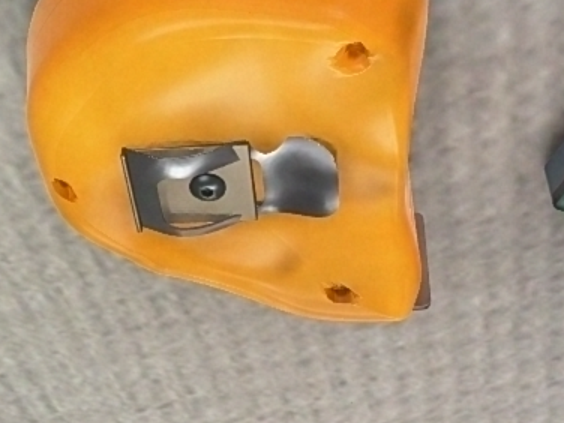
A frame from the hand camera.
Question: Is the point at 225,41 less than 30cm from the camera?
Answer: Yes

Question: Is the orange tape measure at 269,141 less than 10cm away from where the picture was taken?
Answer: No

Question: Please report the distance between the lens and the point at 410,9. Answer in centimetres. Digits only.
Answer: 17.8

